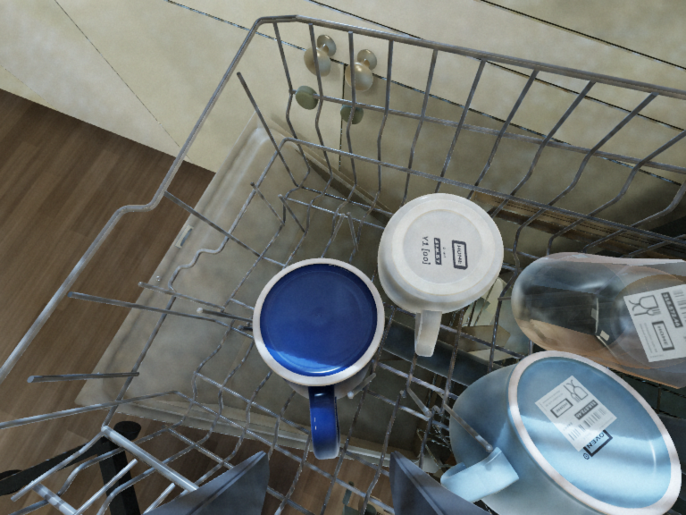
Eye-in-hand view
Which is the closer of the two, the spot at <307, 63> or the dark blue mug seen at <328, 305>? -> the dark blue mug seen at <328, 305>
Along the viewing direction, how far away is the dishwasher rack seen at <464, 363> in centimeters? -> 28.6 centimeters
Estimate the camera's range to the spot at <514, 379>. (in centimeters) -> 15.6 centimeters
